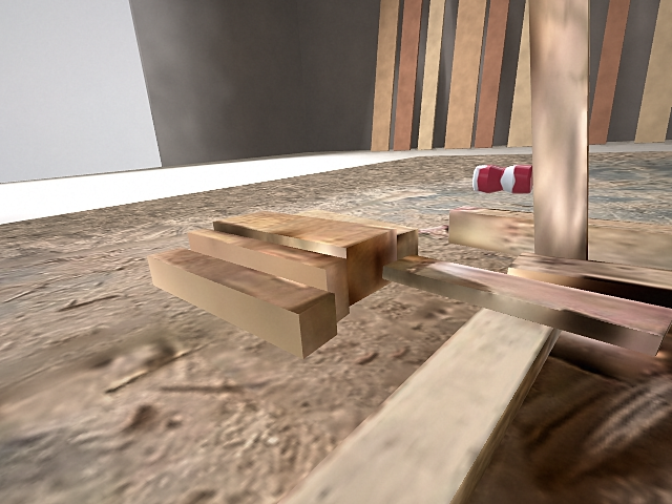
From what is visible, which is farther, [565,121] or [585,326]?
[565,121]

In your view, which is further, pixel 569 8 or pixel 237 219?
pixel 237 219

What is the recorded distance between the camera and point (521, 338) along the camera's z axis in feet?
0.892

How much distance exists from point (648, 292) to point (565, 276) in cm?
6.0

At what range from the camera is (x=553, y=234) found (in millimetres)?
388

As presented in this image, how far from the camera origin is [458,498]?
0.529 feet

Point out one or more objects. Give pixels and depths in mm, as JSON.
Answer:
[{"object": "crushed can", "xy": [517, 184], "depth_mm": 926}, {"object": "slat", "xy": [620, 328], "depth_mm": 245}]

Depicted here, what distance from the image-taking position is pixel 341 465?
17.6 centimetres

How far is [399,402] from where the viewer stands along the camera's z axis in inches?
8.48

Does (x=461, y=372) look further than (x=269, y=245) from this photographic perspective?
No

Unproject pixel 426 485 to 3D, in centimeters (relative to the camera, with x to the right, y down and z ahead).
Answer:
(4.1, 10.4, 16.2)

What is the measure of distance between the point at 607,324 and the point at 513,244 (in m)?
0.267

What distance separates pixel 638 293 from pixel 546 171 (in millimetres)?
142

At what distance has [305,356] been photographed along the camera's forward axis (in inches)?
11.75

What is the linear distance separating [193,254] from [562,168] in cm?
42.9

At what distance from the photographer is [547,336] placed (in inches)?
10.71

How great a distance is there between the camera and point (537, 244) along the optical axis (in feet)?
1.312

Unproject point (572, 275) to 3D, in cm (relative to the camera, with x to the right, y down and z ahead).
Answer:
(22.1, 2.2, 34.0)
